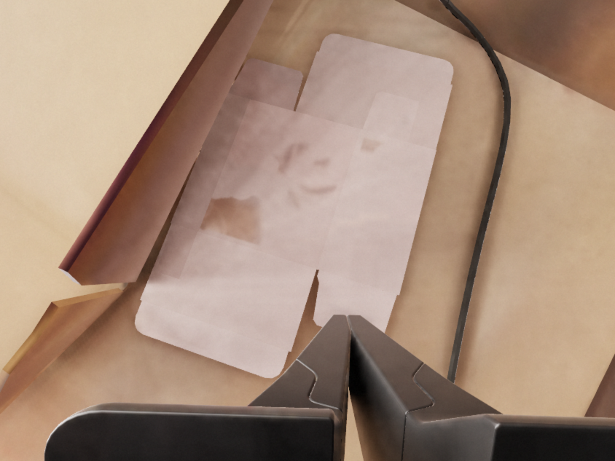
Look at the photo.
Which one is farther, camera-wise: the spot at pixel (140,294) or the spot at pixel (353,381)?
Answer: The spot at pixel (140,294).
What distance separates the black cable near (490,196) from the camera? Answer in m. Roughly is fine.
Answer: Approximately 0.19 metres.
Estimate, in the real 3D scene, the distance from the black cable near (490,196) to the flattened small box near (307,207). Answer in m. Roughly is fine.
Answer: Approximately 0.10 metres.
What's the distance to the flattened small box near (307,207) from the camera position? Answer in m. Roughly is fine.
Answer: Approximately 0.19 metres.
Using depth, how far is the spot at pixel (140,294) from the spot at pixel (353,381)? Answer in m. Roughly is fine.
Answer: Approximately 0.14 metres.
